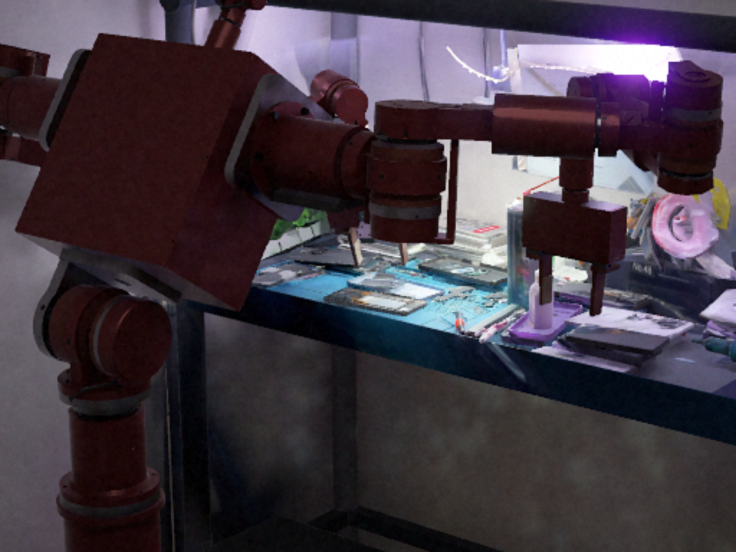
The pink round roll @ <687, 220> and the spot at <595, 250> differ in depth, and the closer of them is the spot at <595, 250>.
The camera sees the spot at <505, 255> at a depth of 9.9 feet.
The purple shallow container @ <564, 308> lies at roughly 9.0 feet from the camera.
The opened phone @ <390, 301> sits 9.3 feet from the camera.
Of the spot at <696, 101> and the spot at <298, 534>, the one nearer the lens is the spot at <696, 101>.
